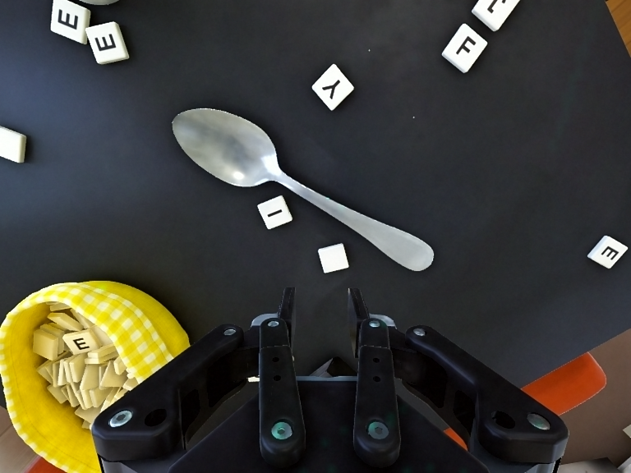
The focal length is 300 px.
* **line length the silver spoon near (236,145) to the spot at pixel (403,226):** 13 centimetres
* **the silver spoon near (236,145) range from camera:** 20 centimetres
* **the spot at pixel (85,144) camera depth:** 20 centimetres
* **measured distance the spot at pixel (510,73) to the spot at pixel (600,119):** 7 centimetres
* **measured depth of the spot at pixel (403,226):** 22 centimetres
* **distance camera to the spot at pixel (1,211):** 22 centimetres
